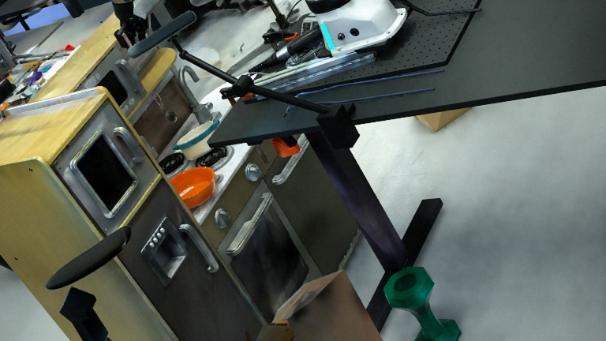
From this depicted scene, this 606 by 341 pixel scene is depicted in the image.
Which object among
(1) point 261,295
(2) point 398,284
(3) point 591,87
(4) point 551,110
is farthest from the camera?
(4) point 551,110

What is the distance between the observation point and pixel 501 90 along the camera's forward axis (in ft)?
7.234

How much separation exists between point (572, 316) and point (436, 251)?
0.579m

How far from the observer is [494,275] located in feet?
9.745

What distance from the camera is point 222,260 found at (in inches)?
112.36

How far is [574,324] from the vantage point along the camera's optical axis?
267.3 cm

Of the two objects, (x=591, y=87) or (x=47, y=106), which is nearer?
(x=591, y=87)

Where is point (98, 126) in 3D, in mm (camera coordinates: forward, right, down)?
(2558, -494, -106)

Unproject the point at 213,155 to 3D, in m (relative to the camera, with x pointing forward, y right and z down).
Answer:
(3.065, -0.259, -0.044)

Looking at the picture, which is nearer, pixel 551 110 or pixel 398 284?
pixel 398 284

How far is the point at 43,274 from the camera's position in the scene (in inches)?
107.23

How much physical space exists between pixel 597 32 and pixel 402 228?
1.283 meters

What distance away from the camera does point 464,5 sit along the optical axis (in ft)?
8.473

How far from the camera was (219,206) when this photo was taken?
2.878 meters

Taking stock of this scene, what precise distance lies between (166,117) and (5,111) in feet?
1.851

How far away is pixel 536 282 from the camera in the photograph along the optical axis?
2863 millimetres

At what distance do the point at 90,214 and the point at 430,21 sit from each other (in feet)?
3.096
